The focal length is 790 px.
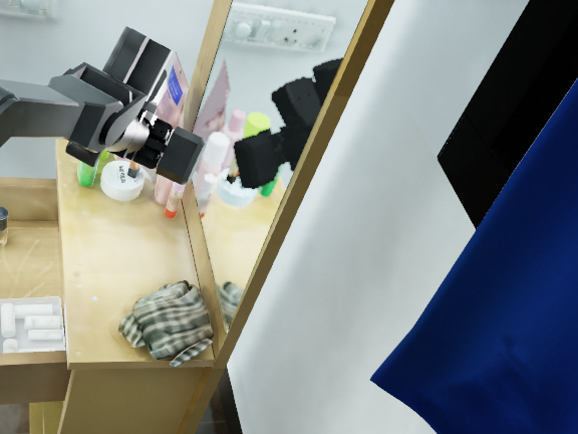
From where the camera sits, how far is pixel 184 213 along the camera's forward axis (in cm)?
109.4

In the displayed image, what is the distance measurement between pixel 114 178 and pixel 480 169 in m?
0.482

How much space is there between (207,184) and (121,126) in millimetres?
232

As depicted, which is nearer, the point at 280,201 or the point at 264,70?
the point at 280,201

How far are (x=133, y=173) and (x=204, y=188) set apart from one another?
121 mm

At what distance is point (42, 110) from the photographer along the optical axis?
643 millimetres

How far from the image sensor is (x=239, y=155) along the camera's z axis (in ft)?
2.918

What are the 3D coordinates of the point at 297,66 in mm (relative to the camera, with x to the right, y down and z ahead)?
(8, -142, 747)

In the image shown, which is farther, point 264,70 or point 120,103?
point 264,70

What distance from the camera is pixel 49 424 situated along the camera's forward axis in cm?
120.3

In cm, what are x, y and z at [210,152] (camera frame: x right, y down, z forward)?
(-10.0, -8.2, 99.3)

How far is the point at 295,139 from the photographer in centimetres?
74.4

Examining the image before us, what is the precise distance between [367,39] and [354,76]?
0.121 feet

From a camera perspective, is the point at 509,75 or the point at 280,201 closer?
the point at 280,201

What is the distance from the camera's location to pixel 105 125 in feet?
2.476

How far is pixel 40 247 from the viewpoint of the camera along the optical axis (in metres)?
1.127

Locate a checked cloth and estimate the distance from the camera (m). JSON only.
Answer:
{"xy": [183, 319], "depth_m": 0.929}

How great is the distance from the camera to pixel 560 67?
2.669ft
